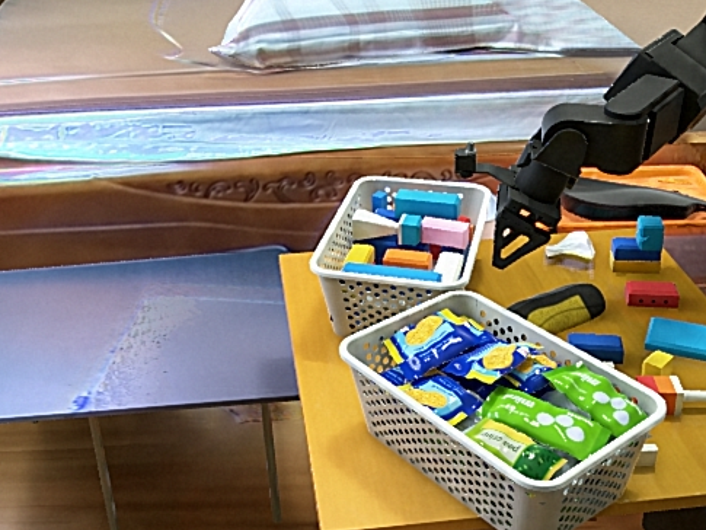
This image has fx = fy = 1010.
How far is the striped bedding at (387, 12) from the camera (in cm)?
203.4
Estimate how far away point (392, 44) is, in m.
2.02
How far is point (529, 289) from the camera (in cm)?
144.2
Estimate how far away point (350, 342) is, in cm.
115.1
